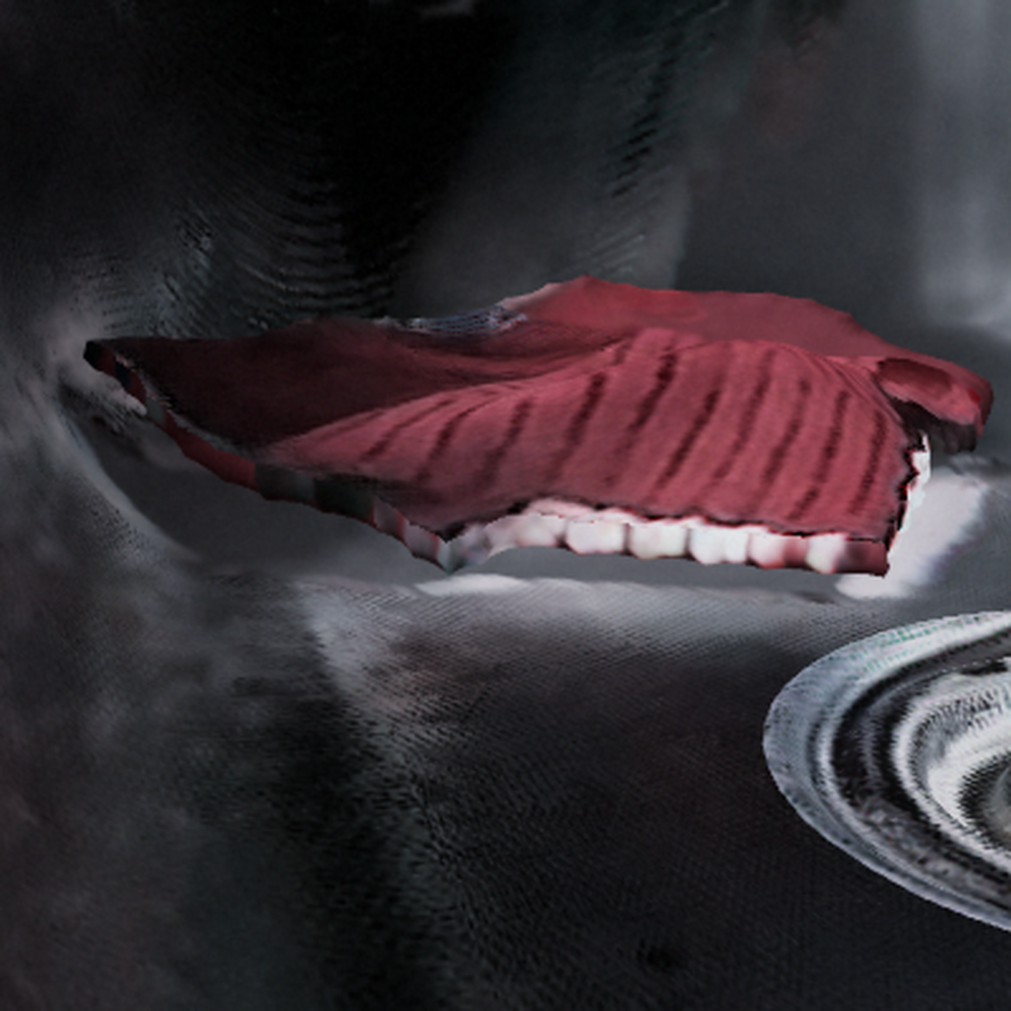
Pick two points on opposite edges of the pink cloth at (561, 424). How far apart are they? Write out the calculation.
Actual size: about 17.6 cm
Edge pixels: (154, 422), (982, 427)
Size in the image = sqrt((982 - 154)^2 + (427 - 422)^2) = 828 px
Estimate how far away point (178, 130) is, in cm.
31.6
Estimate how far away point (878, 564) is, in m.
0.235
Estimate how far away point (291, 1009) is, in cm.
12.4
